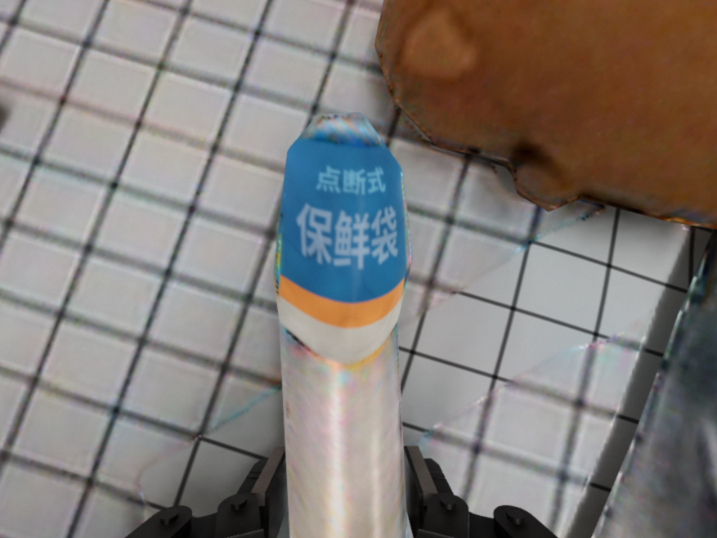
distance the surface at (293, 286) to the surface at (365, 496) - 76 millimetres.
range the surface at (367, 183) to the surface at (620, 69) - 92 millimetres.
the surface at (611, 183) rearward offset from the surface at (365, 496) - 25 millimetres.
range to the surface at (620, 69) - 105 millimetres.
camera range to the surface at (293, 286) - 124 millimetres.
